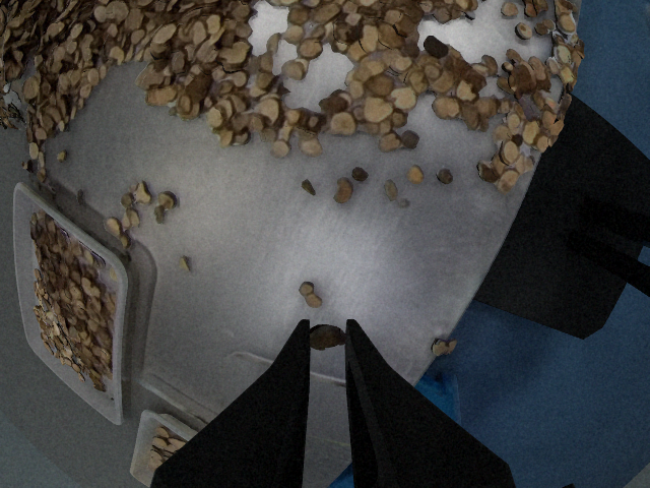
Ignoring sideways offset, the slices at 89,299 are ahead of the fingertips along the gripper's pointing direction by 11.3 cm.
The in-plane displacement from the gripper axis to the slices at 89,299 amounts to 24.4 cm to the left and 9.2 cm down.
